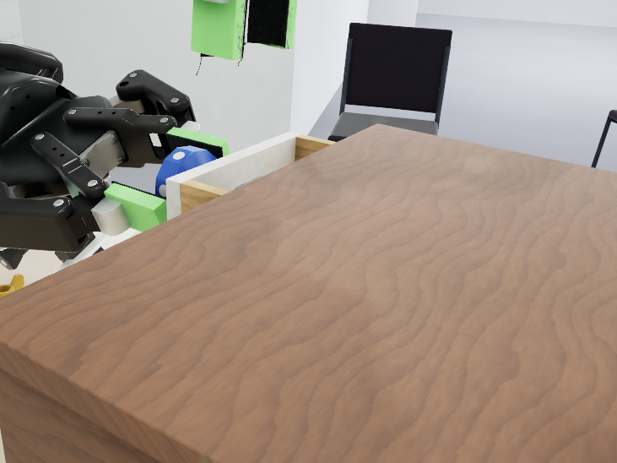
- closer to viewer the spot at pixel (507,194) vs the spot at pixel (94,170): the spot at pixel (507,194)
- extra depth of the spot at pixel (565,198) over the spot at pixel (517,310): 0.078m
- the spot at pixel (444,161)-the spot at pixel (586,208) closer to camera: the spot at pixel (586,208)
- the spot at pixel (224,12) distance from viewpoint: 0.269m
